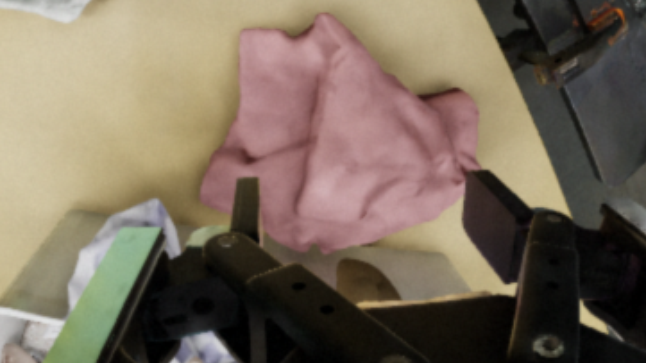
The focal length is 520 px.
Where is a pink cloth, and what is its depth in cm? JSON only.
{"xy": [392, 156], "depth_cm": 34.0}
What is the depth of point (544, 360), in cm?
6.7
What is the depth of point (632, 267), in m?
0.114
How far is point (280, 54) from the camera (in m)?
0.380
